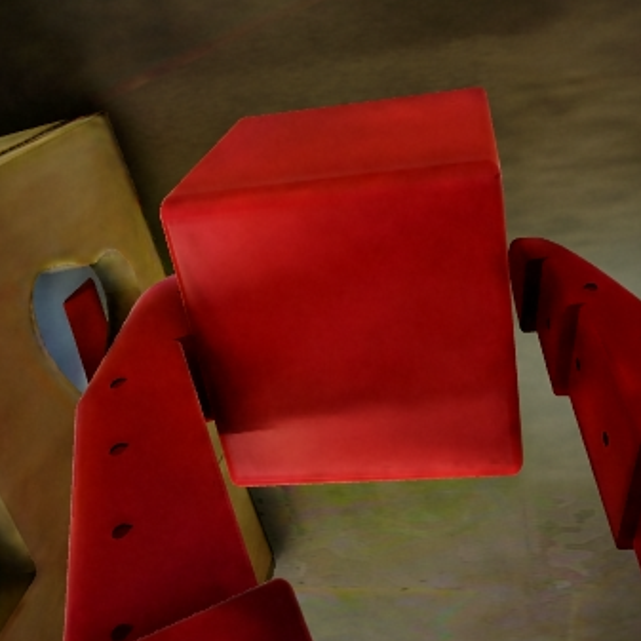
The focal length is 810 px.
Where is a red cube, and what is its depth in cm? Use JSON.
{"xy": [347, 299], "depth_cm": 8.6}
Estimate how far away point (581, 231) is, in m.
0.184
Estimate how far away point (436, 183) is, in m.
0.080
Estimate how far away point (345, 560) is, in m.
0.232
